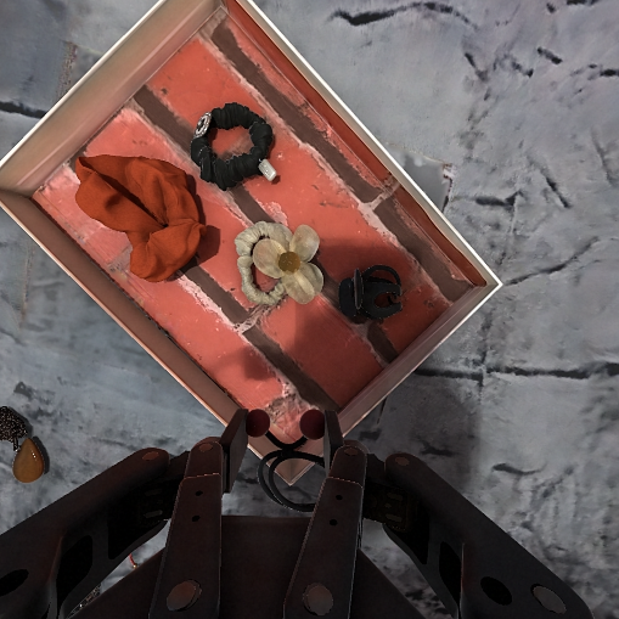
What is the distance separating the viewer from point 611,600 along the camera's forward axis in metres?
0.282

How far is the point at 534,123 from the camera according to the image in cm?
25.3

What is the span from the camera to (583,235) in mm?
264

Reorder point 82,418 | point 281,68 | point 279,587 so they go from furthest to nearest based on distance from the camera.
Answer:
1. point 82,418
2. point 281,68
3. point 279,587

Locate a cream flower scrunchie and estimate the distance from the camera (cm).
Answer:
(274, 251), 22.5 cm

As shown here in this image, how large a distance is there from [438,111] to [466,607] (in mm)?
315

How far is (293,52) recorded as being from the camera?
0.205 m

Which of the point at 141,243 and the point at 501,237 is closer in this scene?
the point at 141,243

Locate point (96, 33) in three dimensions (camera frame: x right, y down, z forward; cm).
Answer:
(-18.1, -23.4, 23.2)

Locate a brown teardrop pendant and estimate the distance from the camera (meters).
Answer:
[29,468], 0.244 meters

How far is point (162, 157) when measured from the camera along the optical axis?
0.237 meters

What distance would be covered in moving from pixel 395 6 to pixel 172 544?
0.373 meters

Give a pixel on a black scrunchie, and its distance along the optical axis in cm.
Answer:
[200, 150], 22.8 cm

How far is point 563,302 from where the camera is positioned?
10.48 inches

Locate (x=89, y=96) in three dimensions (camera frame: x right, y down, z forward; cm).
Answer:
(-16.9, -16.3, 21.0)

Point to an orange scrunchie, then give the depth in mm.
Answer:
(148, 189), 208 mm

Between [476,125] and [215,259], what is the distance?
0.263 meters

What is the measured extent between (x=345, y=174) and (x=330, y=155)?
0.022 m

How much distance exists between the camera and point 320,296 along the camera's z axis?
250 mm

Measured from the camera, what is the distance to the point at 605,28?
0.251m
